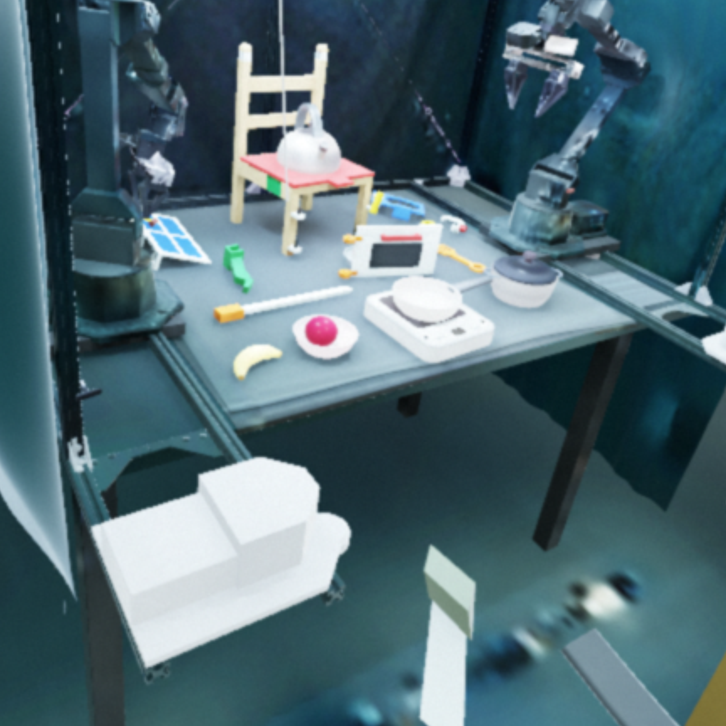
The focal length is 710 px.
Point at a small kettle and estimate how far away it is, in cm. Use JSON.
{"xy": [305, 153], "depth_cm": 138.3}
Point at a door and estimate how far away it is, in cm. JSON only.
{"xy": [368, 241], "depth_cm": 132.6}
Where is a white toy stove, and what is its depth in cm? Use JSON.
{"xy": [471, 336], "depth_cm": 114.2}
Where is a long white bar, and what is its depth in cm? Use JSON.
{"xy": [224, 311], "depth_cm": 113.7}
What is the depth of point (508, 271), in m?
1.317
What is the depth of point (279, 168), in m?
1.407
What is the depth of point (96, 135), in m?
0.975
